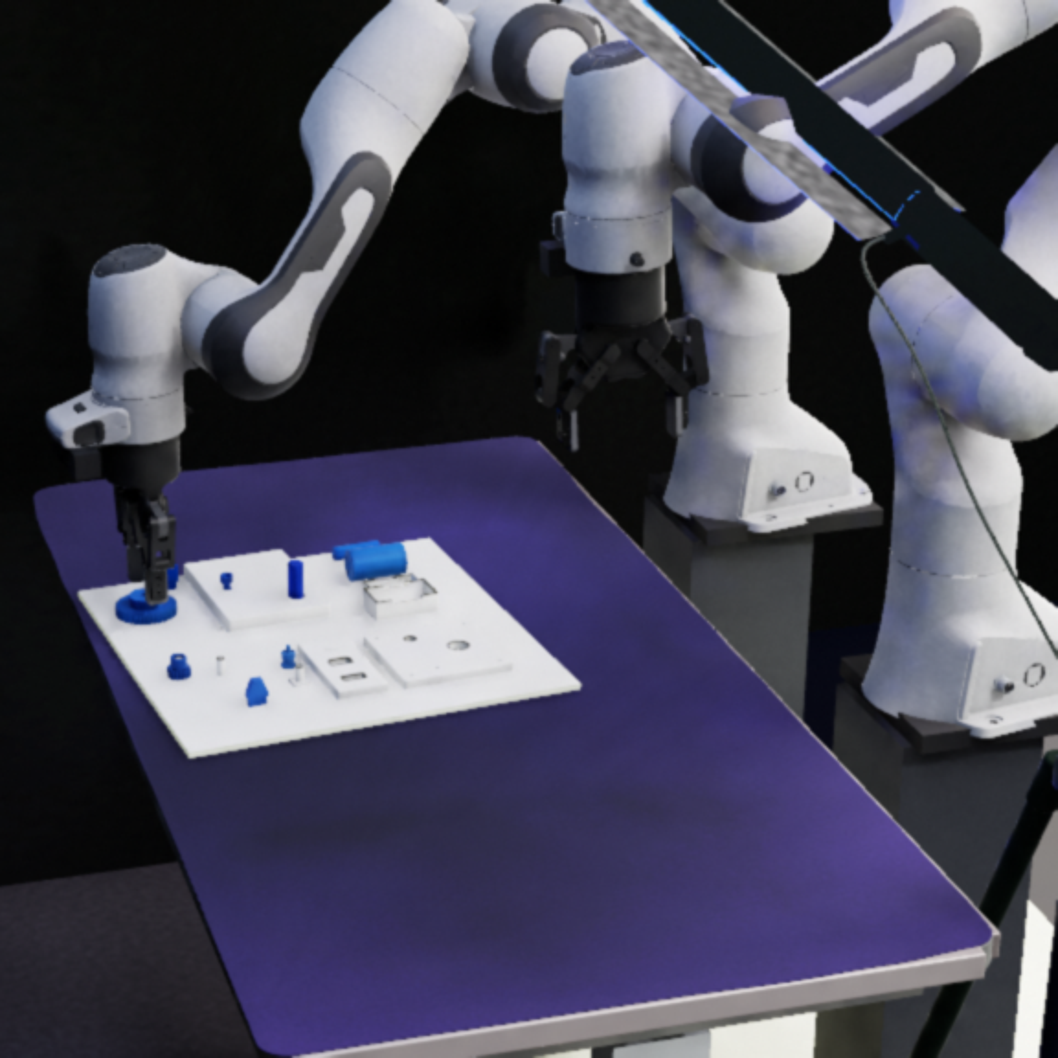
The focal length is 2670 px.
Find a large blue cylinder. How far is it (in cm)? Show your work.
Location: (375, 557)
Endpoints: (345, 566), (407, 557)
Size in pixels = sqrt((407 - 345)^2 + (566 - 557)^2) = 63 px
Real size ≈ 6.4 cm
Distance = focal length * real size / size in pixels = 2670 * 6.4 / 63 = 271.2 cm
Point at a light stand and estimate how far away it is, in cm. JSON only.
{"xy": [713, 26], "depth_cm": 212.8}
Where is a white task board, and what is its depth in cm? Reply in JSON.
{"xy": [344, 630], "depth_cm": 261.2}
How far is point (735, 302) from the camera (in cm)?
278.7
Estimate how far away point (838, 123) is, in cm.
206.4
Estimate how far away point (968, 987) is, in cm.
220.1
